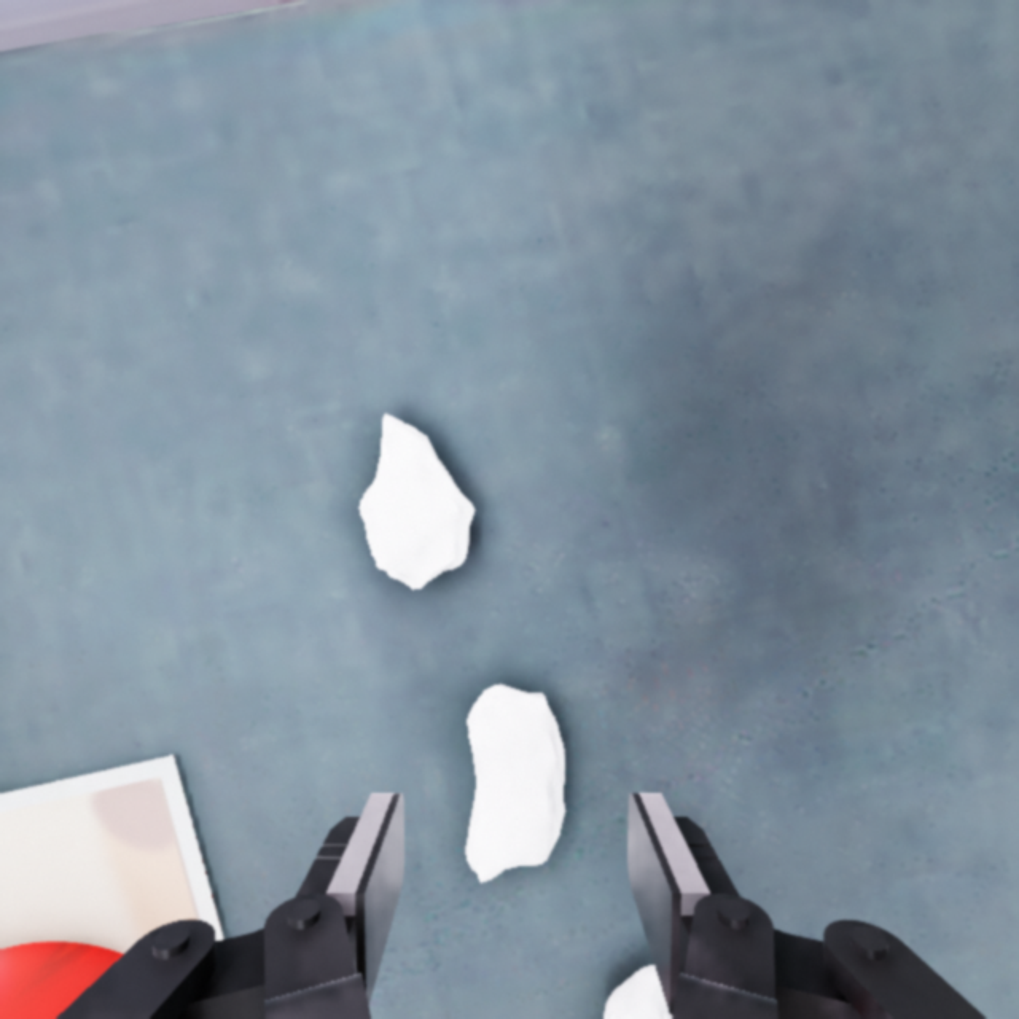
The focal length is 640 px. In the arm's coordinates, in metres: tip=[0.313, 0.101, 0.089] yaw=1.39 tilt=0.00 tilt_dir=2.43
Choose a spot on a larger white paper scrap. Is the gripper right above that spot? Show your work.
Larger white paper scrap: at (529, 749)
Going straight down, the gripper lands at: (514, 781)
Offset right in the picture ≈ 0.004 m
Offset up in the picture ≈ 0.009 m
Picture right, in the arm's axes = (cos(yaw), sin(yaw)) = (cos(1.39), sin(1.39)) = (0.180, 0.984)
Picture up, in the arm's axes = (-sin(yaw), cos(yaw)) = (-0.984, 0.180)
Move = offset right · picture right + offset up · picture up = 0.004 · (0.180, 0.984) + 0.009 · (-0.984, 0.180) = (-0.008, 0.006) m
Goal = tip + move = (0.313, 0.101) + (-0.008, 0.006) = (0.305, 0.107) m
Length of the move = √((-0.008)² + 0.006²) = 0.010 m
Lined up (within 0.02 m)? 0.010 < 0.02, so yes
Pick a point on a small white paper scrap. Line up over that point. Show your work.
Small white paper scrap: at (437, 529)
Going straight down, the gripper lands at: (514, 781)
Offset right in the picture ≈ -0.020 m
Offset up in the picture ≈ 0.067 m
Picture right, in the arm's axes = (cos(yaw), sin(yaw)) = (cos(1.39), sin(1.39)) = (0.180, 0.984)
Picture up, in the arm's axes = (-sin(yaw), cos(yaw)) = (-0.984, 0.180)
Move = offset right · picture right + offset up · picture up = -0.020 · (0.180, 0.984) + 0.067 · (-0.984, 0.180) = (-0.070, -0.008) m
Goal = tip + move = (0.313, 0.101) + (-0.070, -0.008) = (0.243, 0.093) m
Length of the move = √((-0.070)² + (-0.008)²) = 0.070 m
Lined up to begin with (within 0.02 m)? 0.070 ≥ 0.02, so no
